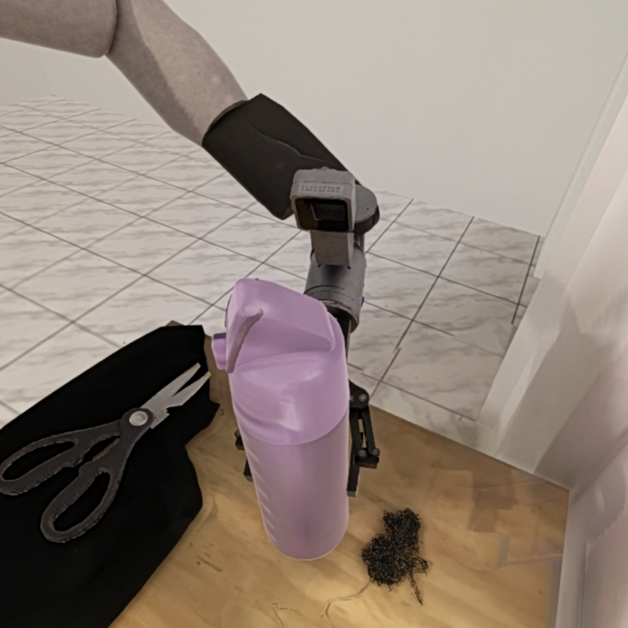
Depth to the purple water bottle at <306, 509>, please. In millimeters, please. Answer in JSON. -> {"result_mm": 308}
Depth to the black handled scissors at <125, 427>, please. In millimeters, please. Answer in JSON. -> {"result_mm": 450}
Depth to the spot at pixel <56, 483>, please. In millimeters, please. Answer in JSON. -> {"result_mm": 412}
